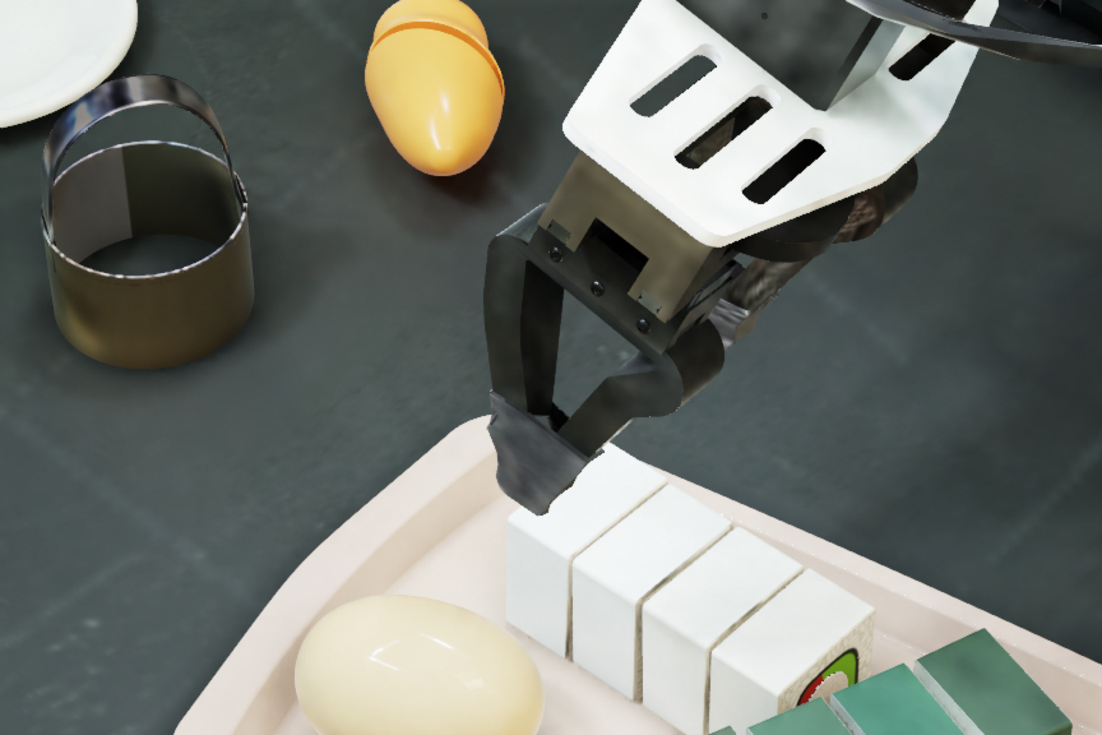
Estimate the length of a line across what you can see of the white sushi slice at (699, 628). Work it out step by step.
Real span ~ 5.0 cm
Opposite edges: (650, 711), (754, 536)
Apparent span = sqrt((754 - 650)**2 + (711 - 536)**2) = 204 px
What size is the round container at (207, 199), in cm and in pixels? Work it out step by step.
Real span ~ 8.1 cm
Opposite edges: (123, 76), (167, 367)
Apparent span = sqrt((167 - 123)**2 + (367 - 76)**2) = 294 px
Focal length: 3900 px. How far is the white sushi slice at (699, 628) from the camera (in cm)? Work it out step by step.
Distance from the camera = focal length * real span / apparent span = 3900 * 5.0 / 204 = 95.6 cm
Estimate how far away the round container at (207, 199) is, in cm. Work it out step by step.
Distance from the camera = focal length * real span / apparent span = 3900 * 8.1 / 294 = 107.4 cm
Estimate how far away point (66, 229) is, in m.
1.071
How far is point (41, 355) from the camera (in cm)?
105.7
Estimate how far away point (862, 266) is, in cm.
108.4
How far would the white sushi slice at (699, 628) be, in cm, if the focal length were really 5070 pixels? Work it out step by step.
Distance from the camera = focal length * real span / apparent span = 5070 * 5.0 / 204 = 124.3 cm
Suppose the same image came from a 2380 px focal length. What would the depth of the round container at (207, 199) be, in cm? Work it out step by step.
Distance from the camera = focal length * real span / apparent span = 2380 * 8.1 / 294 = 65.6 cm
